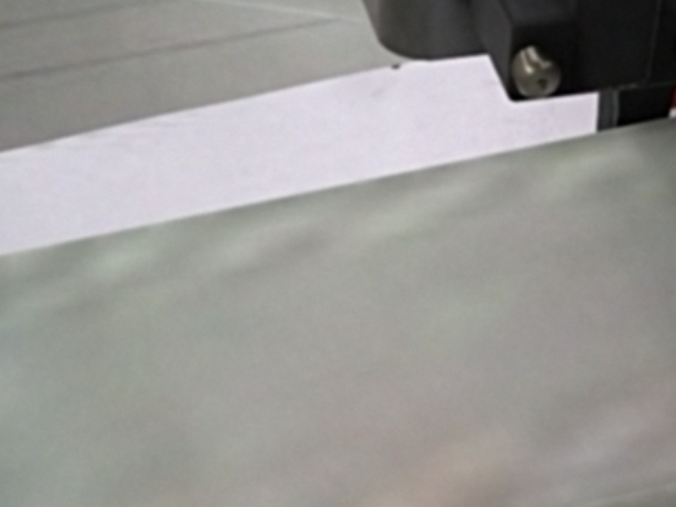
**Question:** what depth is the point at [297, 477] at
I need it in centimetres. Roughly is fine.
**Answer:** 23

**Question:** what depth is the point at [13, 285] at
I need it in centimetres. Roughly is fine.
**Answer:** 26

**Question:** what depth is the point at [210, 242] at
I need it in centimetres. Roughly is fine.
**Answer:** 26

